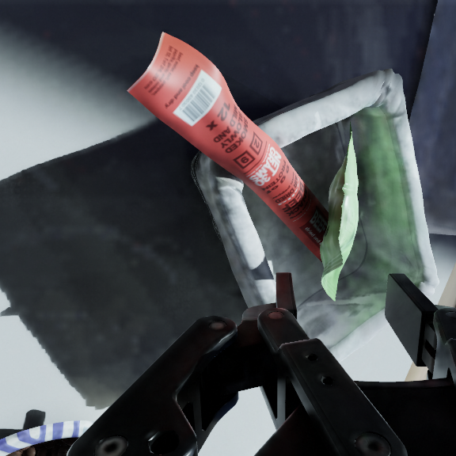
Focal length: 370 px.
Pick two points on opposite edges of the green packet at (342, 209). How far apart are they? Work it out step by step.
Real size ≈ 10.7 cm
Edges: (329, 296), (353, 146)
Apparent size = sqrt((353 - 329)^2 + (296 - 146)^2) = 152 px
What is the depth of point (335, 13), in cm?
30.1
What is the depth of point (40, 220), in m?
0.238
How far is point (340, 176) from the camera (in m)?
0.240
